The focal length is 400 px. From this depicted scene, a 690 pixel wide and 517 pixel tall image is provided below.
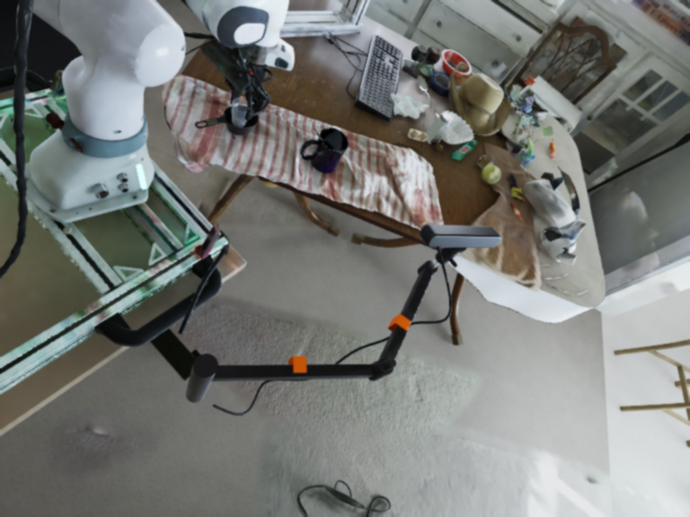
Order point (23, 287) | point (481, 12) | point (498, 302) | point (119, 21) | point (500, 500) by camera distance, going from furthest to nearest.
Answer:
point (481, 12) > point (500, 500) > point (498, 302) > point (23, 287) > point (119, 21)

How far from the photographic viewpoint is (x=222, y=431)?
4.782 ft

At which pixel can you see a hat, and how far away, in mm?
(472, 107), 1500 mm

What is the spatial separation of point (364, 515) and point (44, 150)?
1533 millimetres

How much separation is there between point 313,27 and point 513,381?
73.85 inches

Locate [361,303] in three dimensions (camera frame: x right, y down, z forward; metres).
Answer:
(0.081, 0.221, 1.942)

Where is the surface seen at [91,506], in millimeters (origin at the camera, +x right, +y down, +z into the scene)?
(-779, 762, 1226)

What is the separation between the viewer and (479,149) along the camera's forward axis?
1.501m

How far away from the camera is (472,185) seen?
4.539ft

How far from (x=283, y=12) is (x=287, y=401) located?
1.332 meters

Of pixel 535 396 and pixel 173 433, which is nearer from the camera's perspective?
pixel 173 433

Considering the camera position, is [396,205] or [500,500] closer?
[396,205]

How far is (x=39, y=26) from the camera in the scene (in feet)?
6.462

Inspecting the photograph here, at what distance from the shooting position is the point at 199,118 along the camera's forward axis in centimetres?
106.1

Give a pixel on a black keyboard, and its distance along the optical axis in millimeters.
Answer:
[380,65], 1473 millimeters

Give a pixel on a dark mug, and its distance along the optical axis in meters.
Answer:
[333, 142], 1.130 meters

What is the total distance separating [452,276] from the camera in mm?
2258

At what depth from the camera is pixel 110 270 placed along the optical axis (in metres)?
0.724

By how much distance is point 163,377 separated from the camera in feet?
4.813

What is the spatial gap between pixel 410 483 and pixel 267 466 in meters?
0.594
